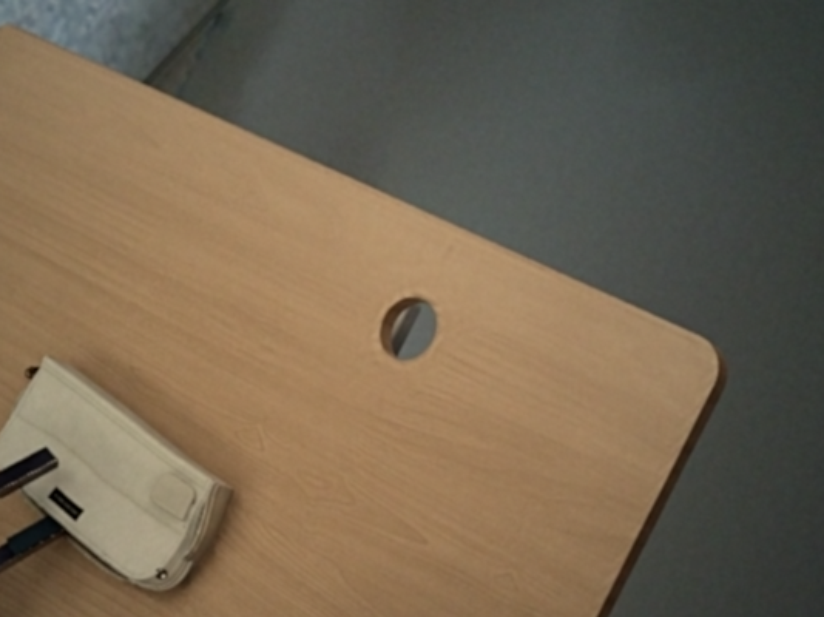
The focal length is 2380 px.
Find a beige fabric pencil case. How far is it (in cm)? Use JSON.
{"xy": [155, 517], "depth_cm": 182.6}
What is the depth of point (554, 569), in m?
1.667
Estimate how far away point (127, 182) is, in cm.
197.4
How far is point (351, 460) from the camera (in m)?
1.783
